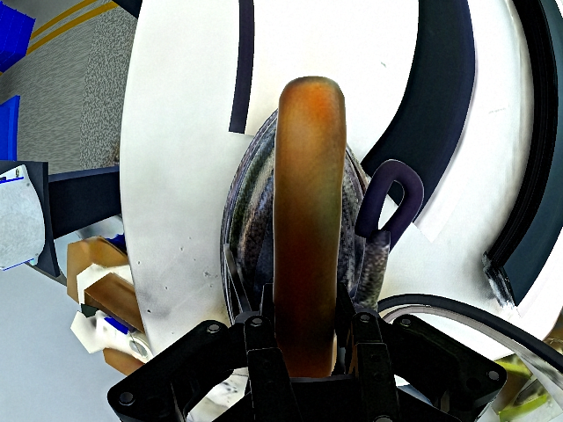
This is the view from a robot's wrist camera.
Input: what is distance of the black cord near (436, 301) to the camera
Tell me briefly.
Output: 0.201 m or so.
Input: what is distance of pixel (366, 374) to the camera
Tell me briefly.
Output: 0.060 m or so.
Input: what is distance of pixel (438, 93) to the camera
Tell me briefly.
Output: 0.204 m or so.
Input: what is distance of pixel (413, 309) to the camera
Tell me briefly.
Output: 0.219 m or so.
